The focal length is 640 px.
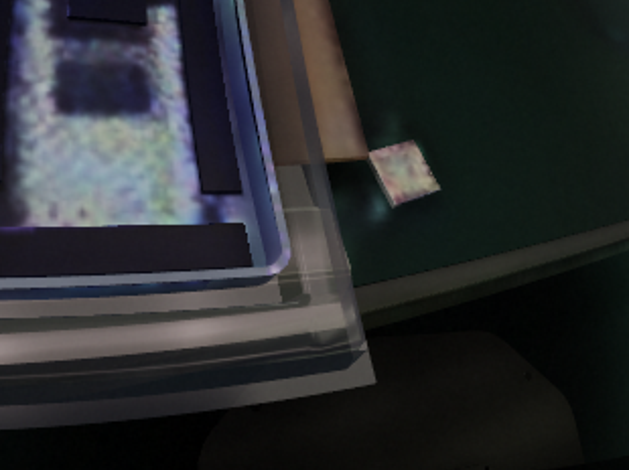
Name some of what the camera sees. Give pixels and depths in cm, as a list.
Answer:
- small square chip (406, 165): 17.4 cm
- shallow rectangular cover (132, 69): 12.8 cm

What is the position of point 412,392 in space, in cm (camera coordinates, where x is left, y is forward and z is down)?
(-11.2, 73.6, 18.8)

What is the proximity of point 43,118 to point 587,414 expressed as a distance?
1.270 metres

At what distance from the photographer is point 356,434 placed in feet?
2.254

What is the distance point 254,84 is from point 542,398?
790mm

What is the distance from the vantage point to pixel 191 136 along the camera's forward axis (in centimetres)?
12.9

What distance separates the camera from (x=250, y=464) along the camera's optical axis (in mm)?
628

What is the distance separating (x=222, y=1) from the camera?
0.144 metres

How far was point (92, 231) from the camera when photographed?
0.365 ft

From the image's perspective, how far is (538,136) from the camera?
0.680 ft

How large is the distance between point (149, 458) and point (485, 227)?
779 mm

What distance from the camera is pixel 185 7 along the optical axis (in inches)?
5.46

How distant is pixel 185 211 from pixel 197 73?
3.2 centimetres

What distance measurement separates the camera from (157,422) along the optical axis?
2.820 ft

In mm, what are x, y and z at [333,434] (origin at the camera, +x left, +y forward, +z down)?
(-16, 677, 219)
